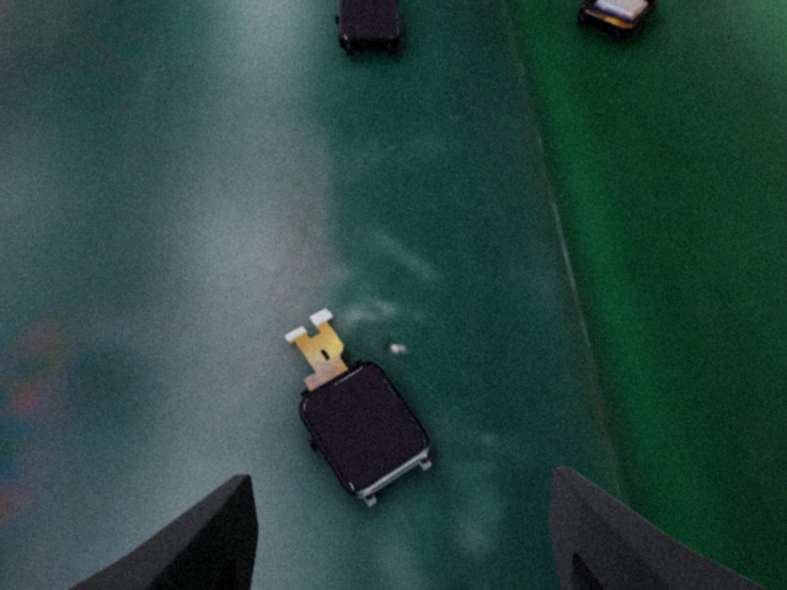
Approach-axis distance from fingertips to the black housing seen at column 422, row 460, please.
95mm.
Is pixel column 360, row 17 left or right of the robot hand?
Left.
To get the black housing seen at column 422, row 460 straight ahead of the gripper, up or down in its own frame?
Down.
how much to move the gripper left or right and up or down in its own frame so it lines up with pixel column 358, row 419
15mm left / 55mm down.
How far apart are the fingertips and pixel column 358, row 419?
120mm.
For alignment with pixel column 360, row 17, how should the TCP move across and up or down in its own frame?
21mm left / 90mm up.
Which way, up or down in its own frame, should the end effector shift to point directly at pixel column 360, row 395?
Down.
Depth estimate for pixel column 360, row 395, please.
237mm.
